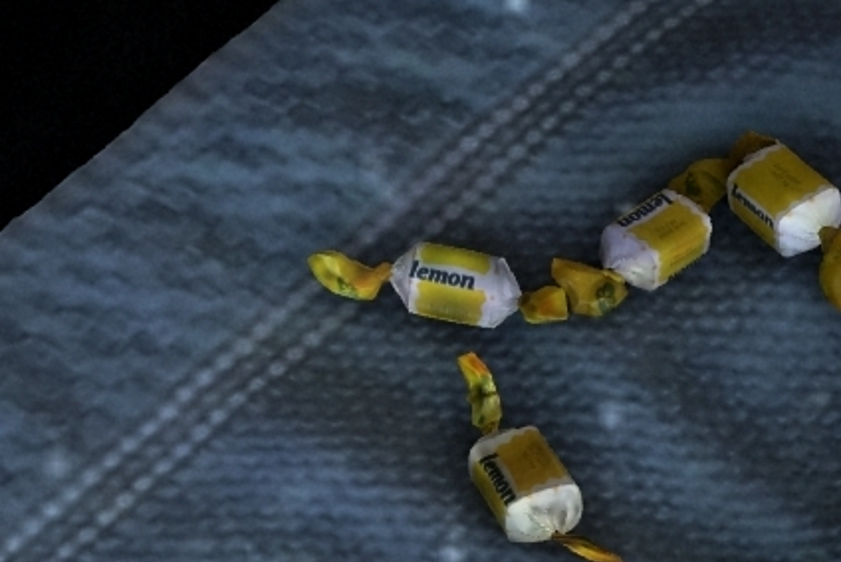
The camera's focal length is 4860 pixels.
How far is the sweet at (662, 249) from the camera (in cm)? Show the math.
Actual span ≈ 1.6 cm
Endpoints: (634, 208), (678, 273)
Span in the image = √((678 − 634)² + (273 − 208)²) = 78 px
Depth = focal length × actual span ÷ span in the image = 4860 × 1.6 ÷ 78 = 99.7 cm
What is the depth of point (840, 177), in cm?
99.6
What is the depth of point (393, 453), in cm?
94.3
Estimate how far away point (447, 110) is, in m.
1.005
